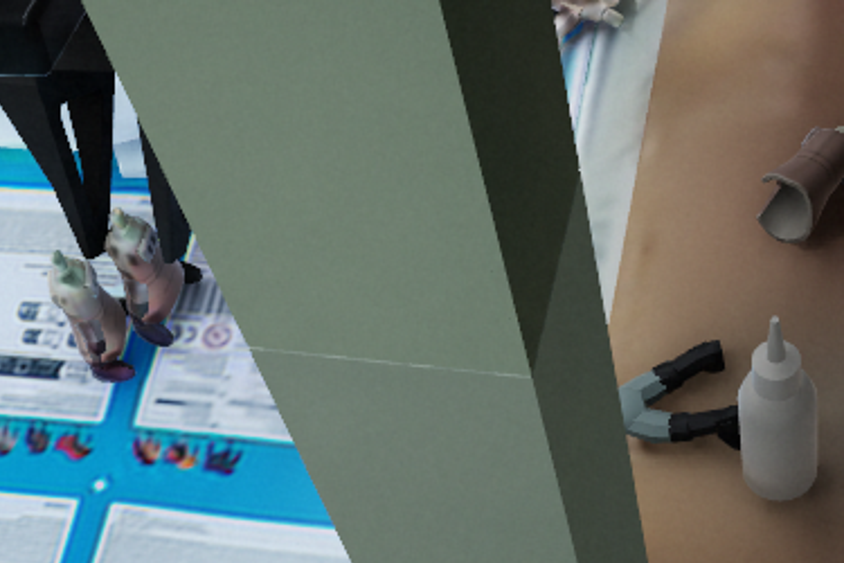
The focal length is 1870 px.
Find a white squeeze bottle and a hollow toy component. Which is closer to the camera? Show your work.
White squeeze bottle: pixel (793, 444), depth ≈ 53.8 cm
Hollow toy component: pixel (793, 226), depth ≈ 61.1 cm
Compare the depths: 53.8 < 61.1
Closer: white squeeze bottle
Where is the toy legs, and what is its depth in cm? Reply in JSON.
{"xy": [647, 422], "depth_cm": 58.1}
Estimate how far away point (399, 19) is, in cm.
24.9
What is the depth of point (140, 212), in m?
0.76
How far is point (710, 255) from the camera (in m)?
0.62
